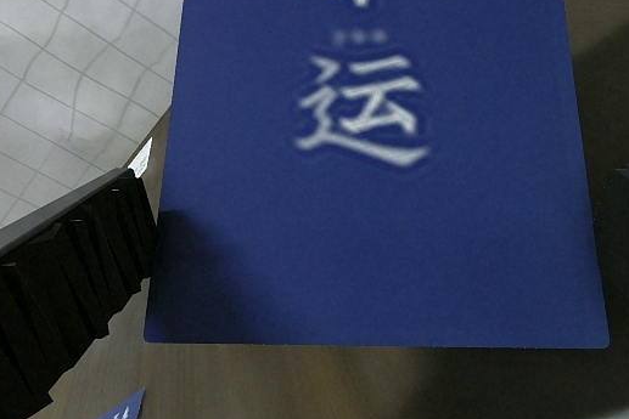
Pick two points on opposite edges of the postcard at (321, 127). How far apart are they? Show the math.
Real size ≈ 9.3 cm
Endpoints: (167, 127), (580, 127)
Apparent size = 580 − 167 = 413 px
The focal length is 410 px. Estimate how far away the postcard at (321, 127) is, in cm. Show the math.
Depth = focal length × real size ÷ apparent size = 410 × 9.3 ÷ 413 = 9.2 cm
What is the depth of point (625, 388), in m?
0.093
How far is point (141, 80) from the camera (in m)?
0.740
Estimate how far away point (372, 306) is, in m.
0.083
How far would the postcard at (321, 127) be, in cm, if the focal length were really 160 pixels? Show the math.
Depth = focal length × real size ÷ apparent size = 160 × 9.3 ÷ 413 = 3.6 cm
